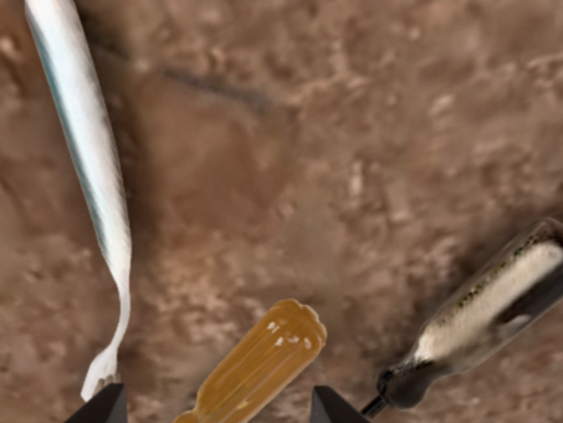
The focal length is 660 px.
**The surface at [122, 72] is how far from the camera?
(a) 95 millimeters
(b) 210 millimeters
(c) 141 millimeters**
(c) 141 millimeters

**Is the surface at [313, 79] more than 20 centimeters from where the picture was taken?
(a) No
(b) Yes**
(a) No

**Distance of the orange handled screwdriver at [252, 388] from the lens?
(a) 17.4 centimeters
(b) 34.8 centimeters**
(a) 17.4 centimeters

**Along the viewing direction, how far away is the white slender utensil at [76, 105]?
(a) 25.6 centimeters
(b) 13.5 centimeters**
(b) 13.5 centimeters

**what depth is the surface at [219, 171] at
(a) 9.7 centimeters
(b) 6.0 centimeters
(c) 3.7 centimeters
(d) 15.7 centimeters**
(d) 15.7 centimeters

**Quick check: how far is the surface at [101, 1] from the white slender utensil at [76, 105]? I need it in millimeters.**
21 millimeters

